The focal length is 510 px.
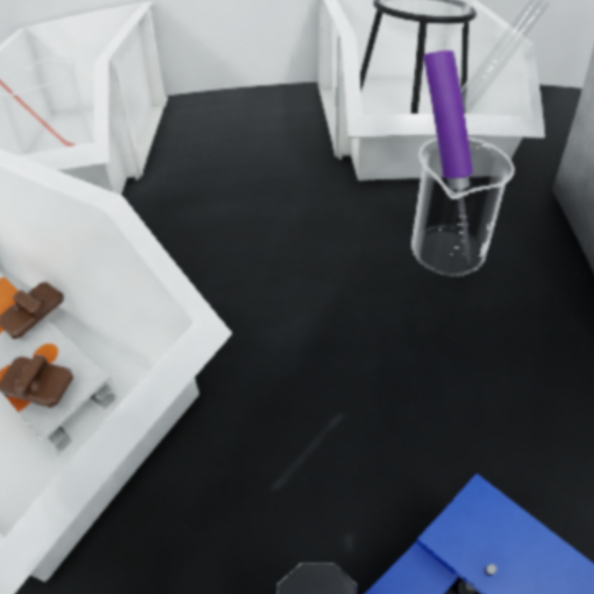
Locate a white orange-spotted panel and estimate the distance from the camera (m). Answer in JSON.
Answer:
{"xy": [46, 339], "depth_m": 0.262}

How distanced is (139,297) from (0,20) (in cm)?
43.0

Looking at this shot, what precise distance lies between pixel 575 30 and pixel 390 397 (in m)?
0.507

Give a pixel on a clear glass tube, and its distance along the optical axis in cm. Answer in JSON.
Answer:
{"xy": [524, 22], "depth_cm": 31.3}

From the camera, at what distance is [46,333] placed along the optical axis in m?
0.266

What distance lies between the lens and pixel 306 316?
29.8cm

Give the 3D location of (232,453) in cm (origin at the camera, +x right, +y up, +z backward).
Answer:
(-3.2, -7.6, -24.0)

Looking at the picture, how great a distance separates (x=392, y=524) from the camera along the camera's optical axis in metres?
0.212

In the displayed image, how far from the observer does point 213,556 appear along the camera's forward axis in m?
0.205

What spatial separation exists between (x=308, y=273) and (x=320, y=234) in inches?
1.54

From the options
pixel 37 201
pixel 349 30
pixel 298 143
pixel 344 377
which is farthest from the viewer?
pixel 298 143

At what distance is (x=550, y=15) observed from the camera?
47.0 centimetres

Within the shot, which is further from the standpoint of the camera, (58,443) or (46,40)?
(46,40)

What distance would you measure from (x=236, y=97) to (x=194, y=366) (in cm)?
38.0

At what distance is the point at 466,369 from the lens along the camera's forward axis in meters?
0.267

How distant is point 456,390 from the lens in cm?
25.8

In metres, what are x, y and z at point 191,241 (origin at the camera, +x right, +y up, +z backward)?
(-0.073, 0.039, -0.349)

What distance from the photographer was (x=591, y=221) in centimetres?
31.4

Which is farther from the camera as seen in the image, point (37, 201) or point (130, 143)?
point (130, 143)
